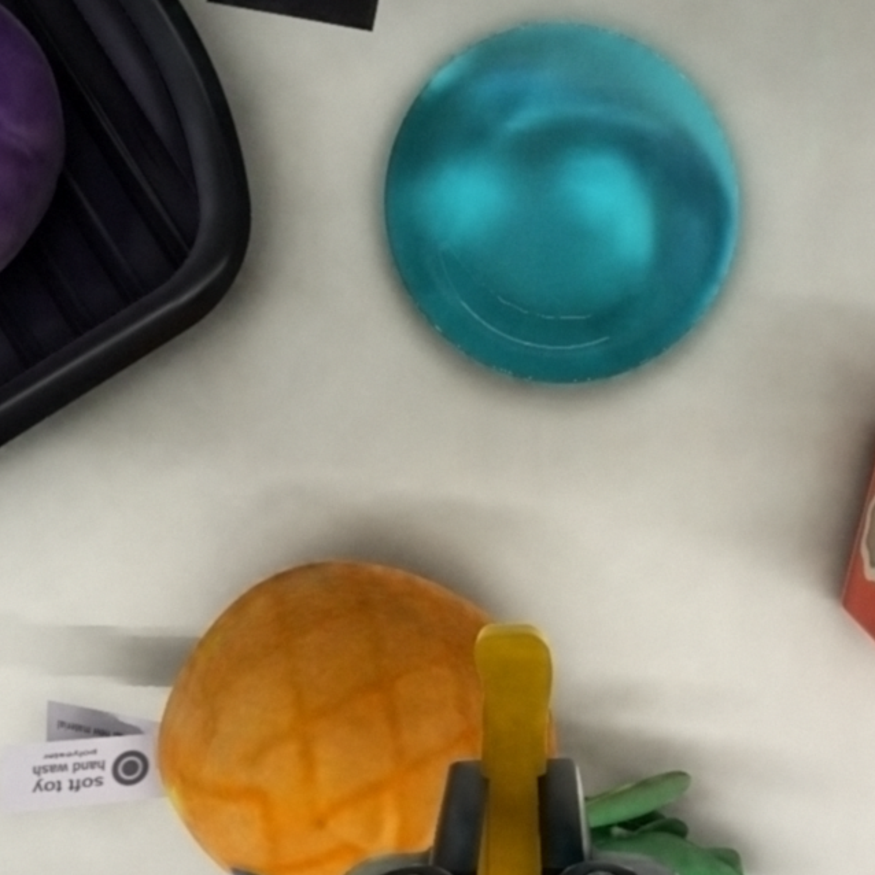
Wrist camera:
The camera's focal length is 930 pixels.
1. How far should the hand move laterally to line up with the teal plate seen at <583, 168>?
2.0 cm right.
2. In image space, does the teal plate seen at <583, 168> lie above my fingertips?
Yes.
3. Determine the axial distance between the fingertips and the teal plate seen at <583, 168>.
About 12.5 cm.
